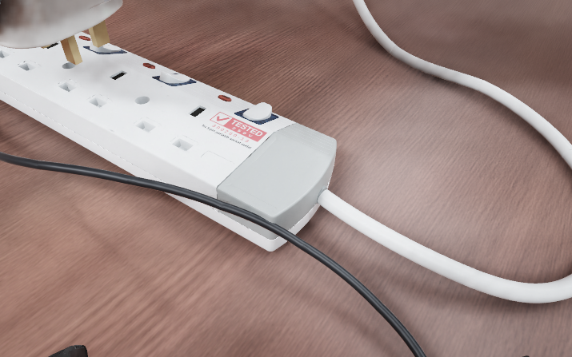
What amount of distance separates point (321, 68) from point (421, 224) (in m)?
0.142

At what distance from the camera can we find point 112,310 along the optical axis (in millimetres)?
147

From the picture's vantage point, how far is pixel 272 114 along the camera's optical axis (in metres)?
0.205

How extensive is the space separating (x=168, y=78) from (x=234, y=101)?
0.119 feet

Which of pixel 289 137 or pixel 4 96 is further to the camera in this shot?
pixel 4 96

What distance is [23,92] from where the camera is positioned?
20.3 centimetres

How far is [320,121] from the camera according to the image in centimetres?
23.7

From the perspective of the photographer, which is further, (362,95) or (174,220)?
(362,95)

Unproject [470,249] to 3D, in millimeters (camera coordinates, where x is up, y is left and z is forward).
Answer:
(-32, -82, 178)

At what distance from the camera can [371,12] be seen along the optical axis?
35.4cm

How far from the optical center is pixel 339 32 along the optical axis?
322 millimetres

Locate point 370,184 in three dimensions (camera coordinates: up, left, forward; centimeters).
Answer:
(-0.3, -4.3, 20.2)

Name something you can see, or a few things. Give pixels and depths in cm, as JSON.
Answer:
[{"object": "black charger cable", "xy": [9, 158], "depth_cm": 15.3}]

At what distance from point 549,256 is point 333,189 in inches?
3.93

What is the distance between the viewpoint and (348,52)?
0.299 metres

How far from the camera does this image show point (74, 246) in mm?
165

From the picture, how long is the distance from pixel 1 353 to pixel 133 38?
0.228m

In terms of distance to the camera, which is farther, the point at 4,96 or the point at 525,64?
the point at 525,64
